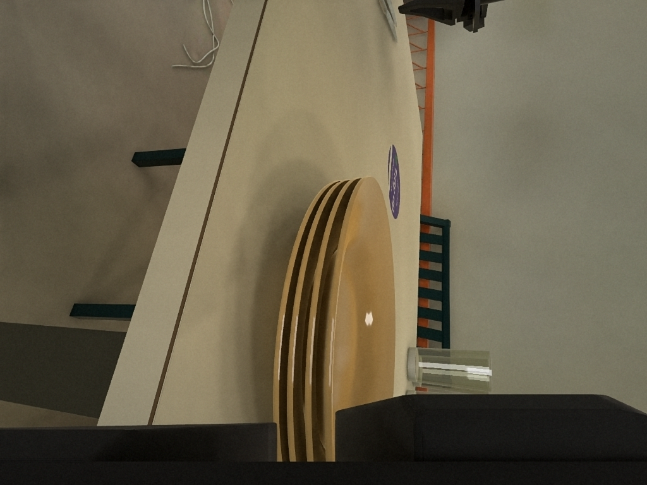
The camera depth at the clear glass at 436,361 is seventy centimetres.
Looking through the camera, the dark green slatted chair at 445,290 is about one hundred fourteen centimetres away.
The distance from the camera to the spot at 366,84 comes out to forty-five centimetres.
A straight line from the clear glass at 436,361 to the dark green slatted chair at 445,290 would be forty-seven centimetres long.
The spot at 356,441 appears at a camera distance of five centimetres.
Relative to the camera, the spot at 227,53 sits at a depth of twenty-one centimetres.
From where the picture was taken, the spot at 237,277 is about eighteen centimetres away.
In the depth comparison of the spot at 350,166 and the spot at 335,217, the closer one is the spot at 335,217.
